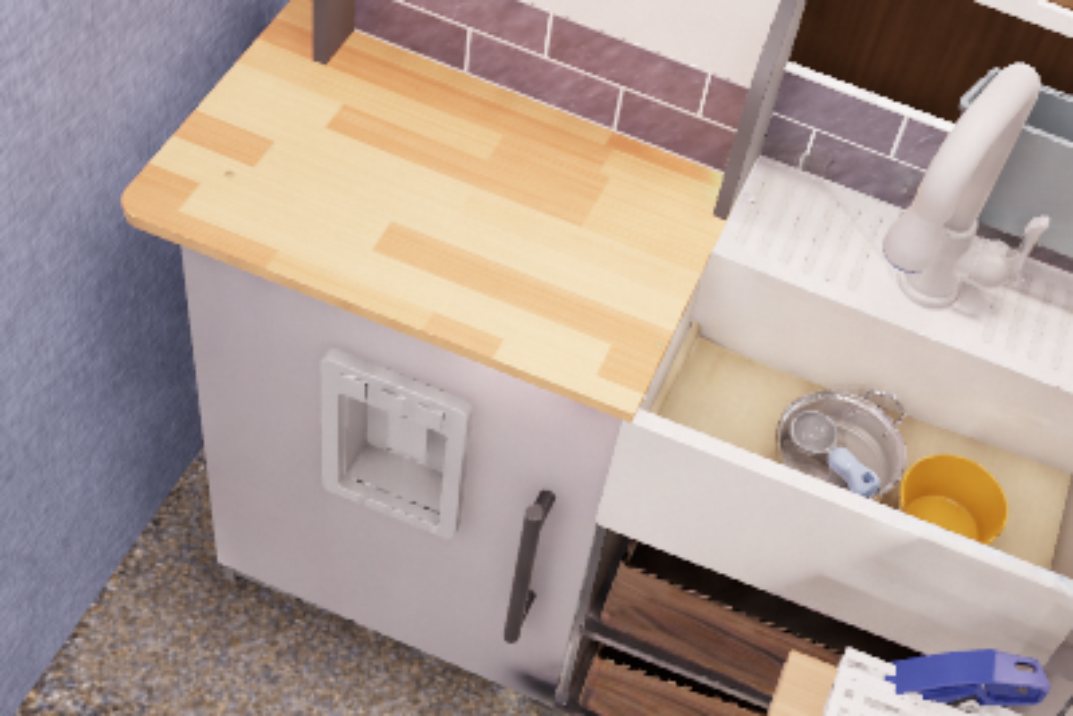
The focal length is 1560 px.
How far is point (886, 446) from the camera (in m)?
1.19
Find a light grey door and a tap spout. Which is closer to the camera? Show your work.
Light grey door: at (427, 435), depth ≈ 121.1 cm
Tap spout: at (948, 202), depth ≈ 97.0 cm
Comparison: 97.0 < 121.1
Closer to the camera: tap spout
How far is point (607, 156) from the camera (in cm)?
121.4
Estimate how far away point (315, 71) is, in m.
1.21
